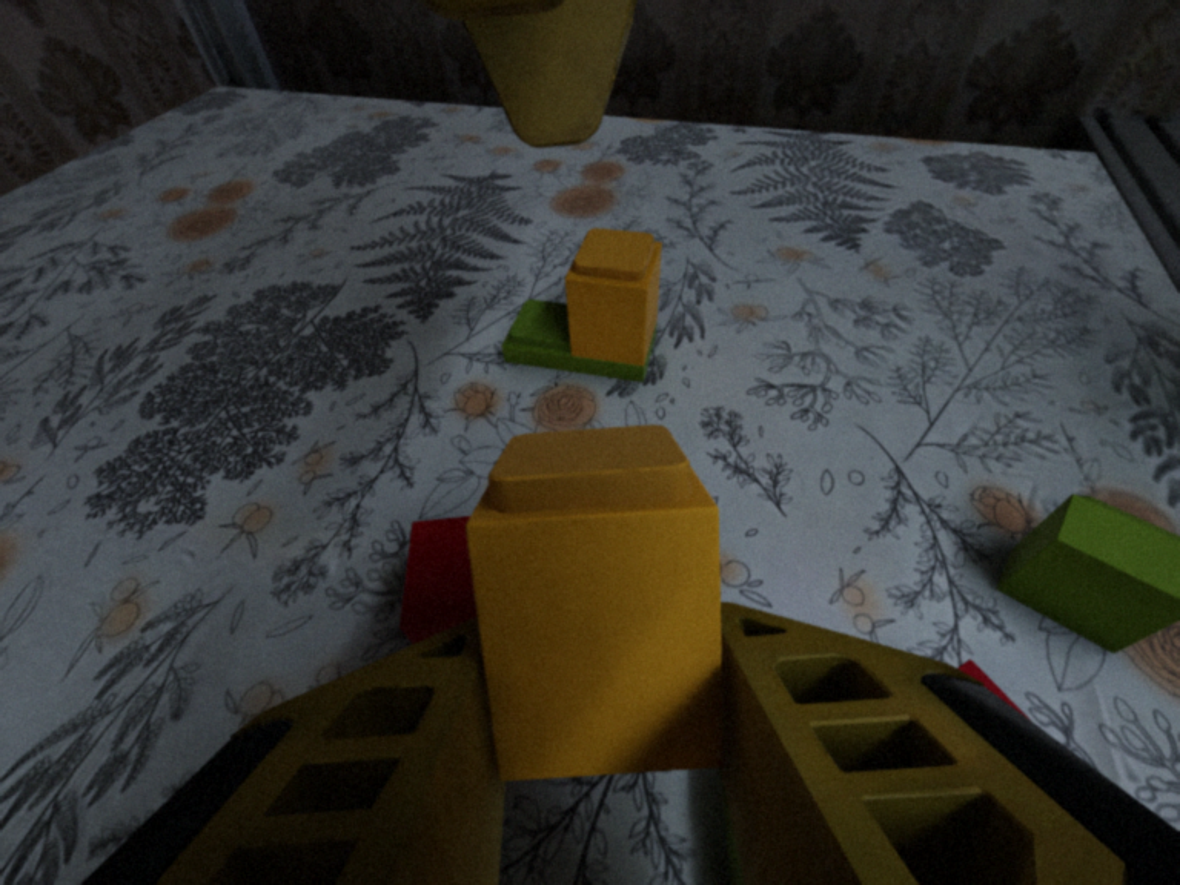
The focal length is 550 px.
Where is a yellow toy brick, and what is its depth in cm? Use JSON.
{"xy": [543, 541], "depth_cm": 6.9}
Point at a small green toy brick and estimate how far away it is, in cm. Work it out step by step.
Pixel: (1094, 541)
Endpoints: (1072, 631), (1130, 514)
Size in pixels = √((1130 − 1072)² + (631 − 514)²) = 131 px
Real size ≈ 3.8 cm
Distance from the camera = focal length × real size ÷ size in pixels = 550 × 3.8 ÷ 131 = 16.0 cm
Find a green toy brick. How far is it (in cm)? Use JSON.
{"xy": [529, 332], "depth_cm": 24.1}
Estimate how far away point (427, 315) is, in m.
0.276
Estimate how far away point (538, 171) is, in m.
0.372
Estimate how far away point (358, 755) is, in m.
0.058
